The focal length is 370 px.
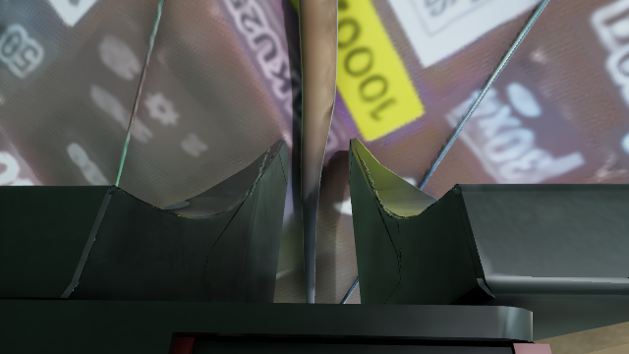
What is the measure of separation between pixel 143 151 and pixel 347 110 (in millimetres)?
105

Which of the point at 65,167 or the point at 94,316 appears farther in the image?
the point at 65,167

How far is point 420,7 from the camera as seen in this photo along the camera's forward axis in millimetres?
132

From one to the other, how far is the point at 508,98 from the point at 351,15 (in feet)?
0.217

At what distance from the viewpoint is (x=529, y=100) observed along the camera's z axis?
13.4 cm

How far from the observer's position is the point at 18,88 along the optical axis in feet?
0.617

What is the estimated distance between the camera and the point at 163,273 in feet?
0.158

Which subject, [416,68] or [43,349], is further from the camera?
[416,68]

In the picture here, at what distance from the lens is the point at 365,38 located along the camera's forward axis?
0.460ft

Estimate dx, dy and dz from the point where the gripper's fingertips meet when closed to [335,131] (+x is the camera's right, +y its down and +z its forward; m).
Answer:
(0.008, -0.003, 0.012)

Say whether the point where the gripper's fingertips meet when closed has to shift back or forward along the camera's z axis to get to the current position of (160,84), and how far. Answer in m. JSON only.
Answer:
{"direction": "forward", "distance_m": 0.024}

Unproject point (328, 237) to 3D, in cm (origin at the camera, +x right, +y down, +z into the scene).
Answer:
(0.7, 2.9, 17.4)

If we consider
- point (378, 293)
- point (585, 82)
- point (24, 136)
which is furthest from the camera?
point (24, 136)

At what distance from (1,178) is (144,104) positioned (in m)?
0.115

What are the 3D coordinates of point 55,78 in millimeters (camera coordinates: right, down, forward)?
(-128, -49, 181)

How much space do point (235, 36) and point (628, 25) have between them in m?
0.139

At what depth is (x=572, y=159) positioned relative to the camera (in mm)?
137

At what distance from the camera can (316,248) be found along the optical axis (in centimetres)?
17.7

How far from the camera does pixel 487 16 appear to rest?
0.128 meters

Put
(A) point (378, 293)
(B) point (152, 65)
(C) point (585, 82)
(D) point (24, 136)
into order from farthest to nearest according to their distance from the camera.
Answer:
(D) point (24, 136), (B) point (152, 65), (C) point (585, 82), (A) point (378, 293)

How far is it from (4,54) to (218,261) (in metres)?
0.194

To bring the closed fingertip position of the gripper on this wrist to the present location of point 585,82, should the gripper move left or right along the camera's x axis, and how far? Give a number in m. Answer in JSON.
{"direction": "right", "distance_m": 0.094}

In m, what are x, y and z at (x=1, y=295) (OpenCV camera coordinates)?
(-0.027, 0.010, 0.032)

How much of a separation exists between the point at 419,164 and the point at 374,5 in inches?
2.52

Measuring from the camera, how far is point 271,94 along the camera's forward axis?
15.7 cm

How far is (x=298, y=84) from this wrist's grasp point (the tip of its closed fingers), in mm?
25

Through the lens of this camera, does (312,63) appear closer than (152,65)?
Yes
